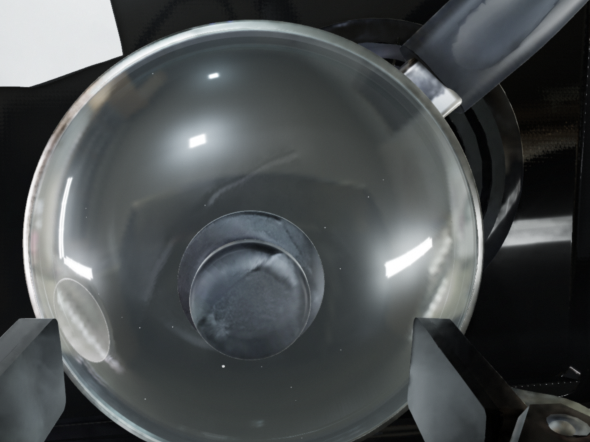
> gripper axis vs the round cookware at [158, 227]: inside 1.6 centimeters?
No.
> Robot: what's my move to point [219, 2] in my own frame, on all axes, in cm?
1.4 left / 10.9 up / 20.5 forward
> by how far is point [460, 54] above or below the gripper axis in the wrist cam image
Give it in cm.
7.4 up
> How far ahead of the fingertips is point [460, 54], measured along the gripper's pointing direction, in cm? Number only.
11.1
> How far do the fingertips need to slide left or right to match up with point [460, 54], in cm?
8.6 right
